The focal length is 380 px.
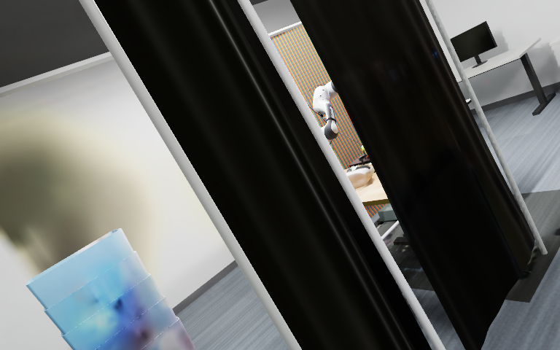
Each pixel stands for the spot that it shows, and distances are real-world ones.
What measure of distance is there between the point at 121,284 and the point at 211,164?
233.3cm

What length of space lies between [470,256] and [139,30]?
1818 millimetres

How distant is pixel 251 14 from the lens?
133.6 centimetres

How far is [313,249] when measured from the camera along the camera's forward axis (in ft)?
4.34

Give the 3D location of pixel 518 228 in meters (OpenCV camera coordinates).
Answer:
(1.411, 0.317, 2.234)

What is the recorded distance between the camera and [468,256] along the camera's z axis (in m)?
1.92

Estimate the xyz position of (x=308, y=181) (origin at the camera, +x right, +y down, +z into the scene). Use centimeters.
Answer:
(11.0, 2.4, 148.1)

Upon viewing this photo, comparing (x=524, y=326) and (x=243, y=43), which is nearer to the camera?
(x=243, y=43)

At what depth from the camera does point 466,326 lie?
5.863 feet

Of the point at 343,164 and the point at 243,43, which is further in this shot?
the point at 343,164

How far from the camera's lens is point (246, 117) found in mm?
1288

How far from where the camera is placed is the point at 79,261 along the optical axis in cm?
279.4

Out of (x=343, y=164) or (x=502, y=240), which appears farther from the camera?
(x=343, y=164)

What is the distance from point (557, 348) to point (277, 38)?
9.674 ft

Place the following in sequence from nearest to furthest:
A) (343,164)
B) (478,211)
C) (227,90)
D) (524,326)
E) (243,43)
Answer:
(227,90) < (243,43) < (524,326) < (478,211) < (343,164)

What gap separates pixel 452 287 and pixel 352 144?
2093mm

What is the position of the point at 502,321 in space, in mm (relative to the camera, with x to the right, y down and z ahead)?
(1128, 746, 1920)

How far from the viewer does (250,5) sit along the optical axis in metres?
1.34

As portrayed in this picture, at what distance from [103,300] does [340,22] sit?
255.6 centimetres

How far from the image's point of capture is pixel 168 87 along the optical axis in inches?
39.45

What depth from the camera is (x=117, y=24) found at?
3.103ft

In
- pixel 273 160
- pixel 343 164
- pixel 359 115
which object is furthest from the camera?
pixel 343 164

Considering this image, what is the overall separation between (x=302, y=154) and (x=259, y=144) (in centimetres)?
30.7
